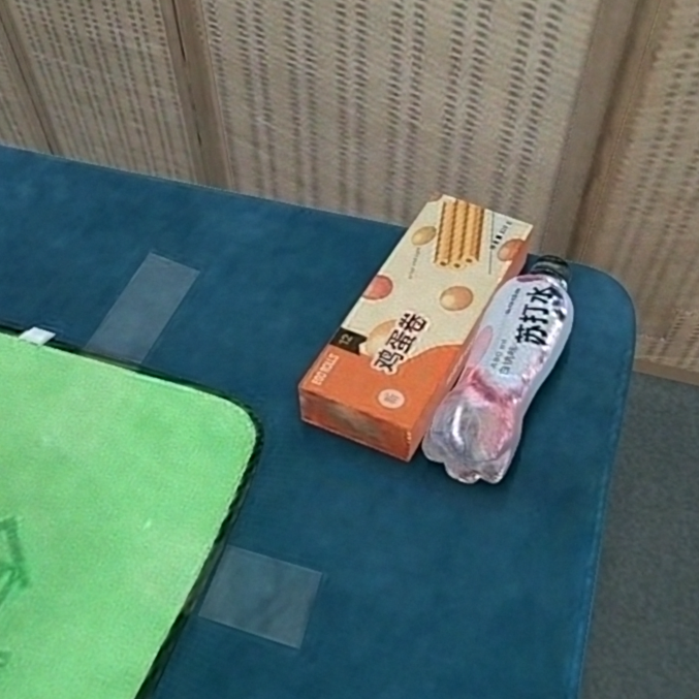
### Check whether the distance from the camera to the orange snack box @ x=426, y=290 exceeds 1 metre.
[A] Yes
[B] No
B

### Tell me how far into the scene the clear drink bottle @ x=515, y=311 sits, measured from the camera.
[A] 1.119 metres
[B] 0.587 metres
B

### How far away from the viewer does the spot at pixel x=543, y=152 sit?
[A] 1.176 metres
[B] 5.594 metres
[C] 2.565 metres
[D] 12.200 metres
A

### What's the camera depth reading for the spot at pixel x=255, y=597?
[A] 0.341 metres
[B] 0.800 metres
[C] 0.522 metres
C

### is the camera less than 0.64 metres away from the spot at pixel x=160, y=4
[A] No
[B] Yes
A

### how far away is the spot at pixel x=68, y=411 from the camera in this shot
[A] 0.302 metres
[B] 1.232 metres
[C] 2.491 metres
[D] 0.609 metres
D

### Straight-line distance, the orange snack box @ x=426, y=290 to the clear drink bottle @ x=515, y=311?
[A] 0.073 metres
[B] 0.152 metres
A

